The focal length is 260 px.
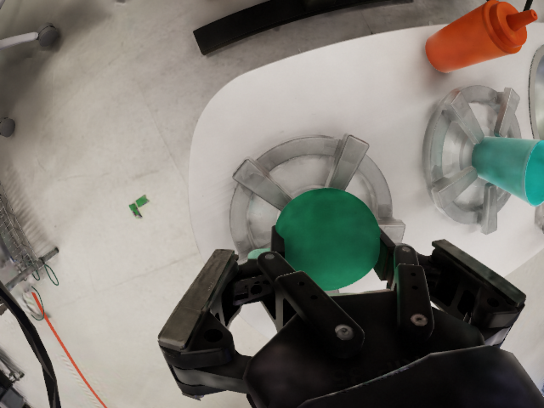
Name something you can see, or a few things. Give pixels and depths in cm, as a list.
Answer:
- office chair [46, 39]: 46.7 cm
- orange bottle [467, 34]: 10.7 cm
- green ball [341, 224]: 12.8 cm

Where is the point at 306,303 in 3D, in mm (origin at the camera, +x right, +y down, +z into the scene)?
(11, 33, 81)

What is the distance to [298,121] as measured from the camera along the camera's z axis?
18.6cm

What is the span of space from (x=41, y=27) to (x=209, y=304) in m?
0.952

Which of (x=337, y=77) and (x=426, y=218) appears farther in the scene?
(x=426, y=218)

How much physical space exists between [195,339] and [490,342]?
0.111 meters

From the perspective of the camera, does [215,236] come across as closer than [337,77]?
No

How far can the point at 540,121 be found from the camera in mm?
223

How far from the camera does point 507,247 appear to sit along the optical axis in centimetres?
22.1

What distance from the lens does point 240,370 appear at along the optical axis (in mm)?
68

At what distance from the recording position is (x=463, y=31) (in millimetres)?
109

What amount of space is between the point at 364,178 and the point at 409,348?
0.478ft

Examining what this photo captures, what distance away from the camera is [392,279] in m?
0.123

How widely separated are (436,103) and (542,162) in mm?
106

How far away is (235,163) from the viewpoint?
0.642 ft

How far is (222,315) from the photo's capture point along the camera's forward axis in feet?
0.322

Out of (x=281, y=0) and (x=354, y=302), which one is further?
(x=281, y=0)

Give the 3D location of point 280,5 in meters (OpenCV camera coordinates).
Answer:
(0.021, -0.465, 0.489)
